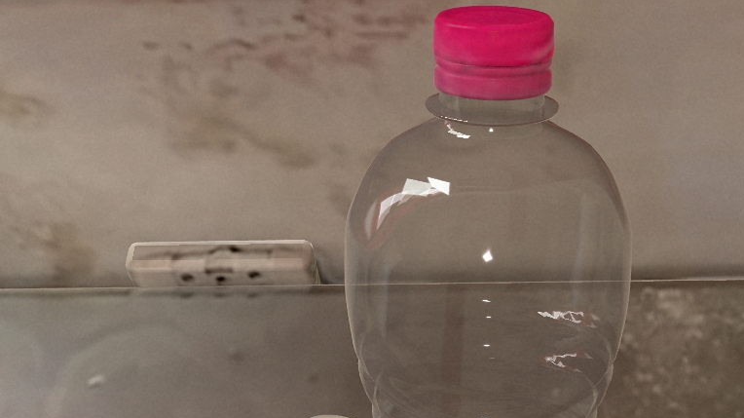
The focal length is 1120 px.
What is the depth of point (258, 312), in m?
0.492
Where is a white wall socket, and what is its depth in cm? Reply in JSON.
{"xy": [181, 271], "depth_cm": 49.1}
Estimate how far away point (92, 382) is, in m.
0.470
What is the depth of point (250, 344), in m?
0.482
